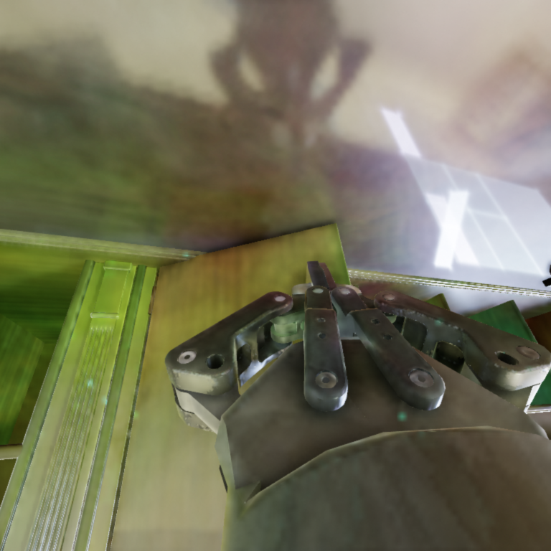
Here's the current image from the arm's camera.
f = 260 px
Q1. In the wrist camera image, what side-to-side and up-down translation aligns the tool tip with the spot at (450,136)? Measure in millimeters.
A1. 70 to the right; 80 up

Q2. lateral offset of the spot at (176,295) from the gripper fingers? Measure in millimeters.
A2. 103 to the left

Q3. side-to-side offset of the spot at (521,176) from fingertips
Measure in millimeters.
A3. 134 to the right

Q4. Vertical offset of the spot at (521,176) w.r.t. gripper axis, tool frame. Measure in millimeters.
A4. 58 up

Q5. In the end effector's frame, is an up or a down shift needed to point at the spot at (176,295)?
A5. down

